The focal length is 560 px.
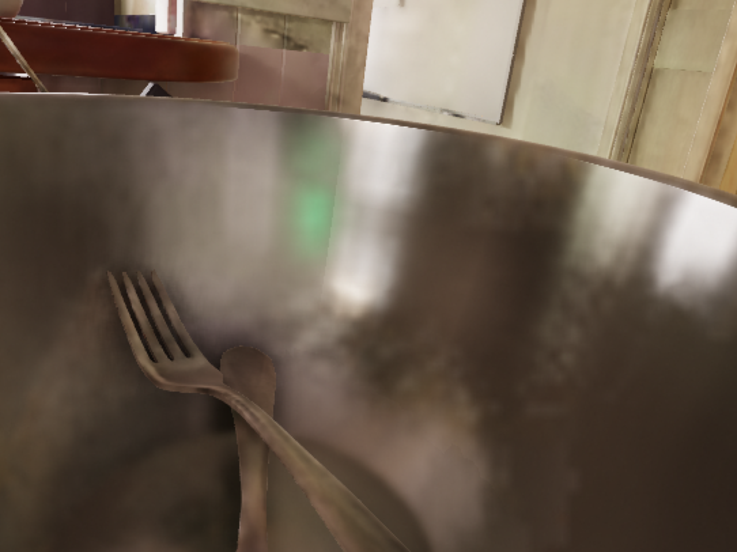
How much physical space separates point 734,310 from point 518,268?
8.8cm

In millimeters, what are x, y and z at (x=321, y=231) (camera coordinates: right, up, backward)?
(-23, 21, -263)

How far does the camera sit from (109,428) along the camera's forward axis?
0.22 metres

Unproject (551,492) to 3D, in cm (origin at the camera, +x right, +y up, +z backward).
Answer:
(5.9, -7.0, -19.1)

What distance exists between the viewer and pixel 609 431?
18.1 cm

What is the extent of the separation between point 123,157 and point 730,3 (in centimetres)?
140.6

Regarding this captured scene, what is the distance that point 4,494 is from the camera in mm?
180

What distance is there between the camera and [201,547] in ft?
0.61

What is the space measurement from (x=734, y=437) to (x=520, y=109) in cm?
162.5

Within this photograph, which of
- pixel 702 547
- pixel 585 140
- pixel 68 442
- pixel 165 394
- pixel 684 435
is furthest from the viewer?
pixel 585 140

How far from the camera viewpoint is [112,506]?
0.20m

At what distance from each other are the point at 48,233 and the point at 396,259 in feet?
0.48

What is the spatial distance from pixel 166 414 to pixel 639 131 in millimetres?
1428

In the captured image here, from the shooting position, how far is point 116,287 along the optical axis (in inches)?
8.80

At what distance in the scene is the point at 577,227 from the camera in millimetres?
206

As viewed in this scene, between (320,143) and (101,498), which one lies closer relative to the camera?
(101,498)

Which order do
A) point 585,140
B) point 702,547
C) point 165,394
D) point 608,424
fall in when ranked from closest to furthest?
point 702,547, point 608,424, point 165,394, point 585,140

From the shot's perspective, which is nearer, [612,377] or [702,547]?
[702,547]

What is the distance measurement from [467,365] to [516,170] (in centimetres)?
8.3

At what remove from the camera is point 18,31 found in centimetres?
40.8

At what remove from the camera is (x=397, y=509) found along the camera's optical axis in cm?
21.6

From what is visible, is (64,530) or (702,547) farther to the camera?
(64,530)

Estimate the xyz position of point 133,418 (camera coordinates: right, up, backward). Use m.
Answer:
(-0.097, -0.058, -0.228)
